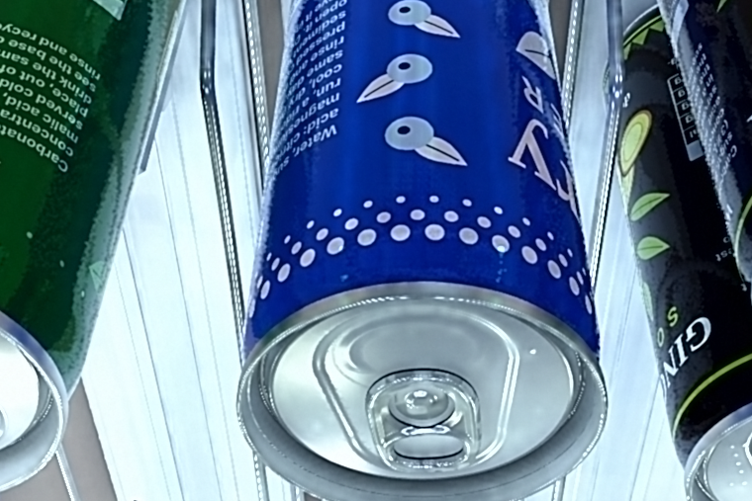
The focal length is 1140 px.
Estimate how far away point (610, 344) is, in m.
0.36
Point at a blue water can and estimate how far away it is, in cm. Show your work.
Pixel: (433, 33)
Edges: (266, 171), (578, 204)
Apparent span = √((578 − 266)² + (204 − 171)²) = 314 px
Real span ≈ 4.9 cm
Distance from the camera = focal length × real span / apparent span = 1140 × 4.9 / 314 = 17.8 cm
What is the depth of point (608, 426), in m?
0.39
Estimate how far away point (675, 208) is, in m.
0.22
